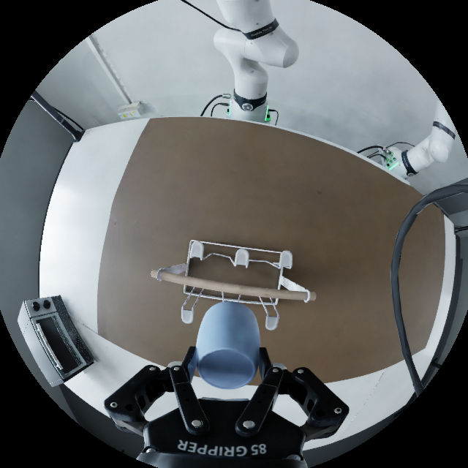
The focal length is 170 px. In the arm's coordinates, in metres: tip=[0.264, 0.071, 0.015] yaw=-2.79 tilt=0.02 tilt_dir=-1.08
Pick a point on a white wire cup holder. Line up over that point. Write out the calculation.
White wire cup holder: at (301, 292)
Going straight down, the gripper lands at: (230, 320)
Error right in the image ~ 0.105 m
Error up in the image ~ 0.045 m
Image right, in the arm's axes = (cos(yaw), sin(yaw)) = (cos(-2.79), sin(-2.79)) = (-0.939, -0.344)
Image up, in the arm's axes = (-sin(yaw), cos(yaw)) = (0.344, -0.939)
Move = error right * image right + error up * image up = 0.105 * (-0.939, -0.344) + 0.045 * (0.344, -0.939) = (-0.083, -0.078) m
Goal = tip + move = (0.264, 0.071) + (-0.083, -0.078) = (0.181, -0.007) m
Distance to move = sqrt((-0.083)**2 + (-0.078)**2) = 0.114 m
Lined up before the move (within 0.02 m)? 0.114 >= 0.02, so no
